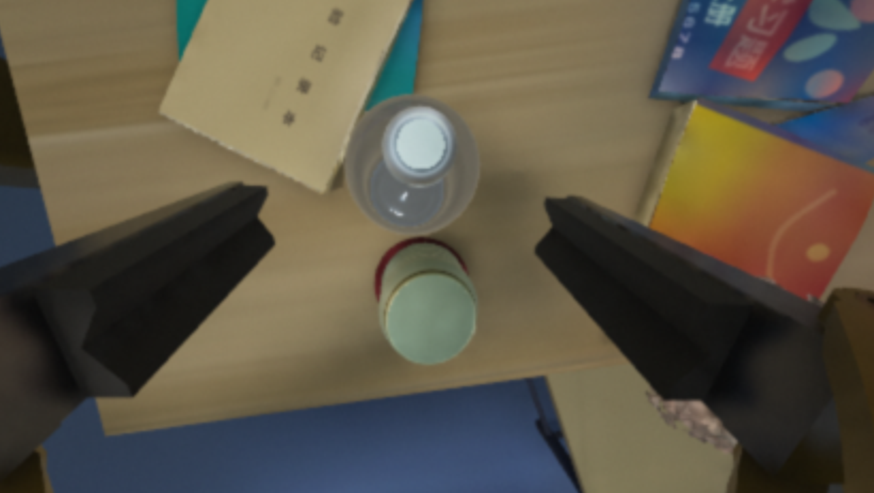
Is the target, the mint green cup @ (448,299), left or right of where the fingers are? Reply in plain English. To grasp the mint green cup @ (448,299), the jaws have to slide right.
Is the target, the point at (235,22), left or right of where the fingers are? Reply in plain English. To grasp the point at (235,22), the jaws have to slide left.
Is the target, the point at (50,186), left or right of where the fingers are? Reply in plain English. To grasp the point at (50,186), the jaws have to slide left.
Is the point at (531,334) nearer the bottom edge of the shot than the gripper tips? Yes.
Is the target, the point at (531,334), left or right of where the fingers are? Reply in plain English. To grasp the point at (531,334), the jaws have to slide right.
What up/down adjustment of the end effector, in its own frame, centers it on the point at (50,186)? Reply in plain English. The up/down offset of the point at (50,186) from the tool axis, in the tool frame, is 0.031 m down.
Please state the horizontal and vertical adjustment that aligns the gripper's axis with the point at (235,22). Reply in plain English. The in-plane displacement from the gripper axis to the point at (235,22) amounts to 0.131 m left and 0.094 m up.
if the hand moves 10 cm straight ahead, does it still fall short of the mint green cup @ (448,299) No
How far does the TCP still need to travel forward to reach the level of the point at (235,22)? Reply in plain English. The along-axis distance from the fingertips to the point at (235,22) works out to 0.196 m.
